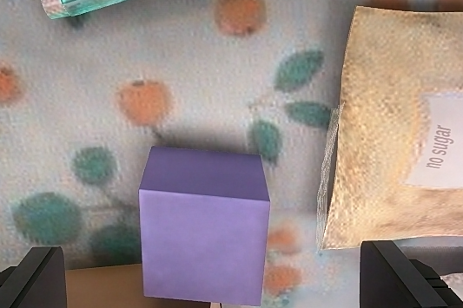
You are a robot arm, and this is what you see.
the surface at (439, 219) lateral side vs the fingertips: Right.
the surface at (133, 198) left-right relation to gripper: Left.
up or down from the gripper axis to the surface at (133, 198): Down.
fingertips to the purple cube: 0.085 metres.
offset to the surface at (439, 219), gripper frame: Right by 0.103 metres, down by 0.022 metres and forward by 0.108 metres.
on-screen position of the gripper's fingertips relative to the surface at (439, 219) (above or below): Below.
